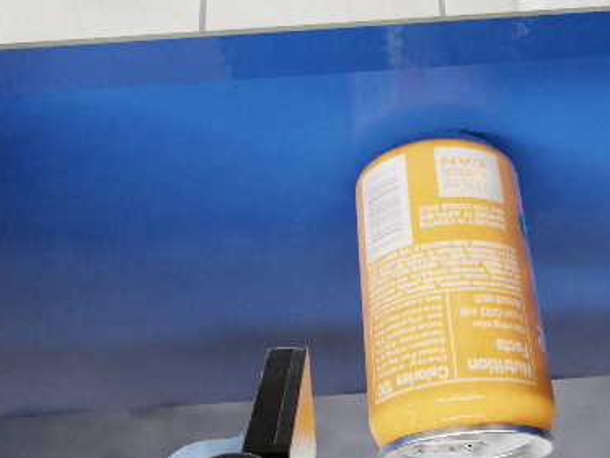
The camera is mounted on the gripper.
Question: What's the as-the-crow-flies distance from the orange soda can seen at 459,248 to pixel 225,152? No need to be exact.
Answer: ~4 in

Question: Need depth of the orange soda can seen at 459,248 from the camera. No need to be exact.
Answer: ~11 in

Question: which is nearer, pixel 464,31 or pixel 302,434
Answer: pixel 302,434

Question: Which has the larger depth value, pixel 490,119 or pixel 225,256?
Answer: pixel 225,256

Question: If you measured straight from pixel 302,434 to pixel 464,31 with a ruler, what would you get? No need to be exact.
Answer: ~7 in

